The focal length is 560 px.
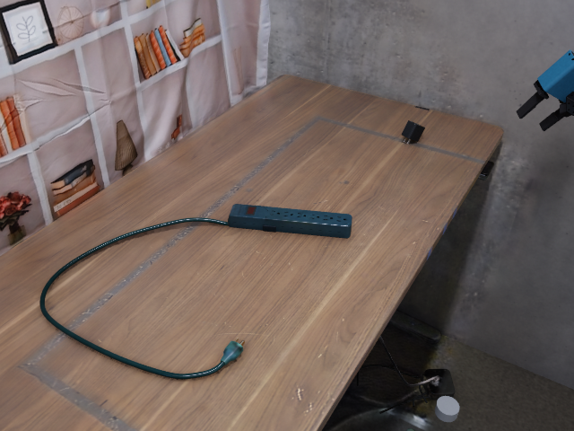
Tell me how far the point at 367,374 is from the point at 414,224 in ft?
2.98

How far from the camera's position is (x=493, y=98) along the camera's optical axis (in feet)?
5.17

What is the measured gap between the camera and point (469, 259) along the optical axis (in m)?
1.88

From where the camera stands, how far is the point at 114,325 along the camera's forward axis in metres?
0.99

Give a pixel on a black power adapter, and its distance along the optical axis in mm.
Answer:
(409, 130), 1489 mm

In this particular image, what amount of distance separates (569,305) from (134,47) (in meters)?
1.50

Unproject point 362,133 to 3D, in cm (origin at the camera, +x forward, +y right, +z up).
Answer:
(156.5, 21.2, 22.9)

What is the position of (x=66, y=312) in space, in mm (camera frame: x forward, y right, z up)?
(1012, -398, -176)

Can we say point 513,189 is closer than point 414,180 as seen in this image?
No

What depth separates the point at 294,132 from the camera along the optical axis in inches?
61.63

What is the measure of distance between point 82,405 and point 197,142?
82.2 centimetres

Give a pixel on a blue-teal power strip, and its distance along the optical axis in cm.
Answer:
(317, 223), 117.7 cm

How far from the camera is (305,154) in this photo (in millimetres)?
1468

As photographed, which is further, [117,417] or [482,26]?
[482,26]

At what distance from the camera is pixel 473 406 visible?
6.116 feet

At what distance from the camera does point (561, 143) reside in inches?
60.55

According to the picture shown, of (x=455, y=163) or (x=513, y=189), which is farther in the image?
(x=513, y=189)

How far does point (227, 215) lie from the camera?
1250mm

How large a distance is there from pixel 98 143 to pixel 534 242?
4.273ft
